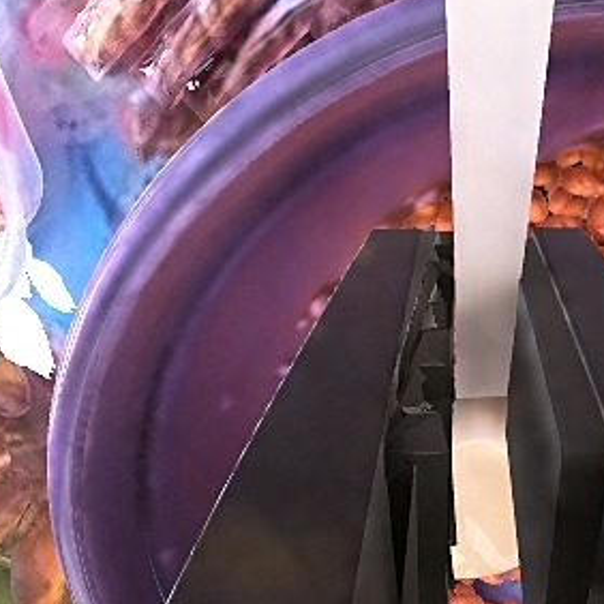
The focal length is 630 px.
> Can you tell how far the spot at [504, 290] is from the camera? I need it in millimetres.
61 mm
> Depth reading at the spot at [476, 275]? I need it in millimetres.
60 mm
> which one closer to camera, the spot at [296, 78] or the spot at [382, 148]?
The spot at [296, 78]
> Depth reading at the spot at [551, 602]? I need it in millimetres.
37 mm
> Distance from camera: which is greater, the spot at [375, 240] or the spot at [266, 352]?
The spot at [266, 352]
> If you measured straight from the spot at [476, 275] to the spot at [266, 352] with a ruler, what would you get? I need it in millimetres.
156 mm
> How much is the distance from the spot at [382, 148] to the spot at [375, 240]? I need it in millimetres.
81 mm
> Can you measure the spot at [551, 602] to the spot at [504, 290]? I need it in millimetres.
33 mm
